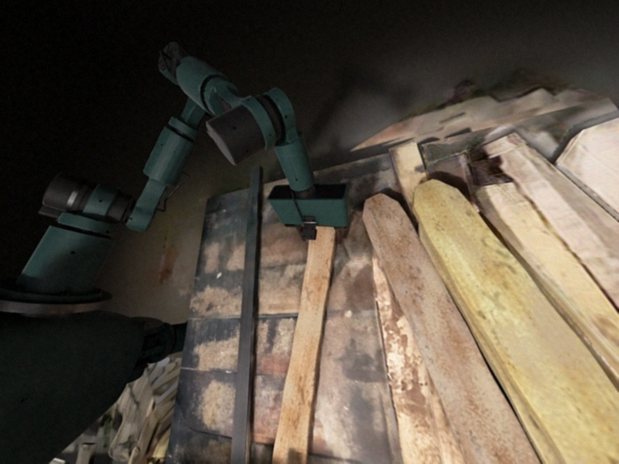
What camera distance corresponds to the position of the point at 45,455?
34.8 centimetres

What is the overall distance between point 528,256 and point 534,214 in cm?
6.8

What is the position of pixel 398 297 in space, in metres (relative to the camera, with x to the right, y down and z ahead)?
(0.167, 0.124, 0.355)

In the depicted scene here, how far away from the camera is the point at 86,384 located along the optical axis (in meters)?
0.388

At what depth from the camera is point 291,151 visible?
26.9 centimetres

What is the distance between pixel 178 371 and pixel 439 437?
1.896 metres

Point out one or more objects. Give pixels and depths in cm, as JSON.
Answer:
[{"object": "yellow wood slat", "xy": [517, 302], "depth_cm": 26.2}, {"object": "light brown wood slat", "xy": [304, 375], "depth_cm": 39.0}, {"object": "long dark grey bar", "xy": [251, 281], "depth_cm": 50.1}, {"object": "rough slat", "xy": [520, 180], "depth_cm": 31.6}]

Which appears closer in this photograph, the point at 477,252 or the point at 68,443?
the point at 477,252

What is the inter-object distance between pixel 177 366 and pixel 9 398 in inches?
64.80

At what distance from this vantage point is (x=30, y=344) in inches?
11.67

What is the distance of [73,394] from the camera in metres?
0.366

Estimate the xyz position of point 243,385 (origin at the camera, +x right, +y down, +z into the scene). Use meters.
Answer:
(-0.148, 0.348, 0.426)

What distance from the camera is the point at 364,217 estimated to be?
0.436 m

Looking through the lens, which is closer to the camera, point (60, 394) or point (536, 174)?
point (536, 174)

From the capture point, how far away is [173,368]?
1.523 metres

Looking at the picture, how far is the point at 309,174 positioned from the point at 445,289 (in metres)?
0.306

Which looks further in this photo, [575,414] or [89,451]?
[89,451]

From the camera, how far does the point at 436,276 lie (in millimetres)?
338
